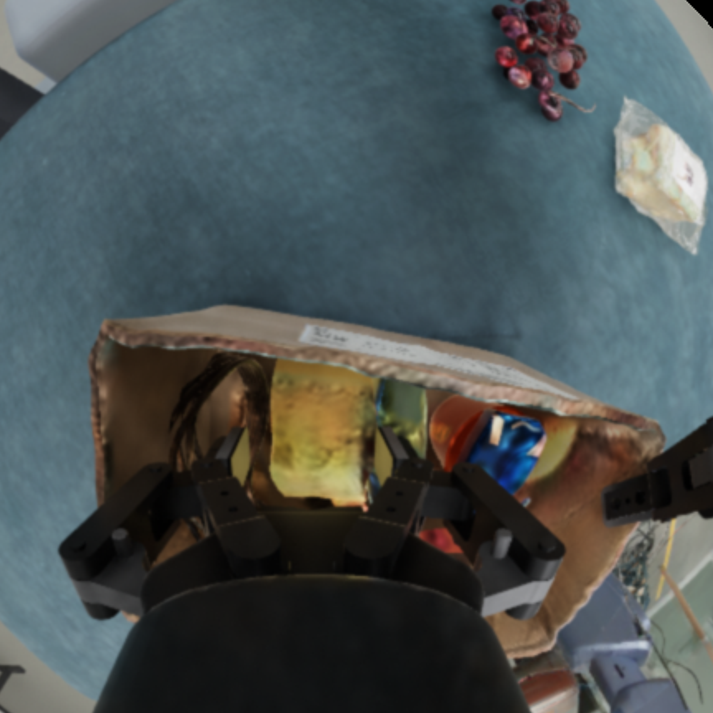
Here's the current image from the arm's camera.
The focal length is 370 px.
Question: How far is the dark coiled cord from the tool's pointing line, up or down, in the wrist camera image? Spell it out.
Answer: up thirty-four millimetres

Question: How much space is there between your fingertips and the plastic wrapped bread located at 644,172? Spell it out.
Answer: three hundred forty-nine millimetres

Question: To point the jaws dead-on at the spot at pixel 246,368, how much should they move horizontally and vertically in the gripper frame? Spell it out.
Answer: left forty-two millimetres, up twenty-three millimetres

